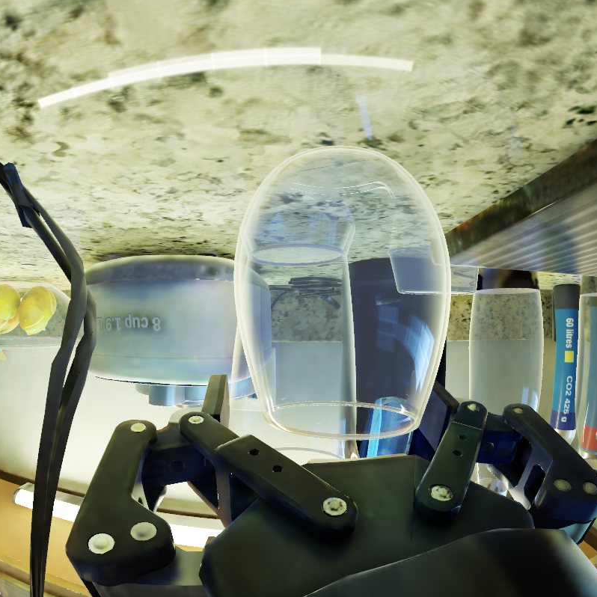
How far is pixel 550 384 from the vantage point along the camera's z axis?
2.115 feet

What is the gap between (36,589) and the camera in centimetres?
2.5

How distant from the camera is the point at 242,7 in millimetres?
57

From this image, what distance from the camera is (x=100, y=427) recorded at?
62.4 cm

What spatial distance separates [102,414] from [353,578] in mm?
752

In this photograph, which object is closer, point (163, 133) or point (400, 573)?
point (400, 573)

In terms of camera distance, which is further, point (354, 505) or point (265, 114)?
point (265, 114)

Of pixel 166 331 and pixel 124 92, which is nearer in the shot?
pixel 124 92

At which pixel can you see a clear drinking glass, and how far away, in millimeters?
(331, 277), 102 millimeters

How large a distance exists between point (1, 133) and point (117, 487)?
0.12 m

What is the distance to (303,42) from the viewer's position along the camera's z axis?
70 mm

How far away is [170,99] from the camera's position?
0.292 ft

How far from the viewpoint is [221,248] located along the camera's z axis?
1.009 ft

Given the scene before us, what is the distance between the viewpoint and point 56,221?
188 millimetres

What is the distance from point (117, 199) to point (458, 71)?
16.9 centimetres

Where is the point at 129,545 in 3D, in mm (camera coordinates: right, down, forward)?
(-33, 50, 52)

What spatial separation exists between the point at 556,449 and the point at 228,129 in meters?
0.15

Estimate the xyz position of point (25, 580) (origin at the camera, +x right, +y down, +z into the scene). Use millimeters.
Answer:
(-422, 453, 302)
